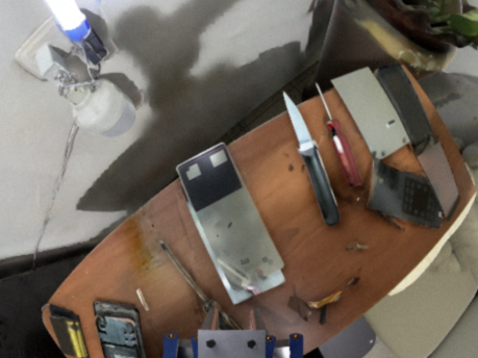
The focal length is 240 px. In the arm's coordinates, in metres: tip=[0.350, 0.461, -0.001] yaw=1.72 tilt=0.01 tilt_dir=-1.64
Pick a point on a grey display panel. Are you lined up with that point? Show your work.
Grey display panel: pixel (243, 264)
Spot straight below the gripper: (235, 293)
Error right in the picture ≈ 0.008 m
Error up in the picture ≈ 0.036 m
Picture right, in the arm's axes = (cos(yaw), sin(yaw)) = (cos(1.72), sin(1.72)) = (-0.149, 0.989)
Picture up, in the arm's axes = (-sin(yaw), cos(yaw)) = (-0.989, -0.149)
Move = error right · picture right + error up · picture up = 0.008 · (-0.149, 0.989) + 0.036 · (-0.989, -0.149) = (-0.037, 0.003) m
New position = tip + move = (0.350, 0.461) + (-0.037, 0.003) = (0.313, 0.464) m
Distance to move = √((-0.037)² + 0.003²) = 0.037 m
Lined up (within 0.02 m)? 0.037 ≥ 0.02, so no
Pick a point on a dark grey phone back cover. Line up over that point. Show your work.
Dark grey phone back cover: pixel (397, 194)
Spot straight below the gripper: (235, 293)
Error right in the picture ≈ 0.210 m
Error up in the picture ≈ 0.114 m
Picture right, in the arm's axes = (cos(yaw), sin(yaw)) = (cos(1.72), sin(1.72)) = (-0.149, 0.989)
Picture up, in the arm's axes = (-sin(yaw), cos(yaw)) = (-0.989, -0.149)
Move = error right · picture right + error up · picture up = 0.210 · (-0.149, 0.989) + 0.114 · (-0.989, -0.149) = (-0.144, 0.191) m
New position = tip + move = (0.350, 0.461) + (-0.144, 0.191) = (0.206, 0.652) m
Distance to move = √((-0.144)² + 0.191²) = 0.239 m
Lined up already (within 0.02 m)? 0.239 ≥ 0.02, so no
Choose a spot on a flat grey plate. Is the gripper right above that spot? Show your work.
Flat grey plate: pixel (363, 110)
Spot straight below the gripper: (235, 293)
Error right in the picture ≈ 0.167 m
Error up in the picture ≈ 0.222 m
Picture right, in the arm's axes = (cos(yaw), sin(yaw)) = (cos(1.72), sin(1.72)) = (-0.149, 0.989)
Picture up, in the arm's axes = (-sin(yaw), cos(yaw)) = (-0.989, -0.149)
Move = error right · picture right + error up · picture up = 0.167 · (-0.149, 0.989) + 0.222 · (-0.989, -0.149) = (-0.244, 0.132) m
New position = tip + move = (0.350, 0.461) + (-0.244, 0.132) = (0.106, 0.593) m
Distance to move = √((-0.244)² + 0.132²) = 0.277 m
Lined up (within 0.02 m)? 0.277 ≥ 0.02, so no
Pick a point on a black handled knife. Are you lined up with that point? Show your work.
Black handled knife: pixel (331, 219)
Spot straight below the gripper: (235, 293)
Error right in the picture ≈ 0.108 m
Error up in the picture ≈ 0.087 m
Picture right, in the arm's axes = (cos(yaw), sin(yaw)) = (cos(1.72), sin(1.72)) = (-0.149, 0.989)
Picture up, in the arm's axes = (-sin(yaw), cos(yaw)) = (-0.989, -0.149)
Move = error right · picture right + error up · picture up = 0.108 · (-0.149, 0.989) + 0.087 · (-0.989, -0.149) = (-0.102, 0.094) m
New position = tip + move = (0.350, 0.461) + (-0.102, 0.094) = (0.248, 0.555) m
Distance to move = √((-0.102)² + 0.094²) = 0.139 m
Lined up (within 0.02 m)? 0.139 ≥ 0.02, so no
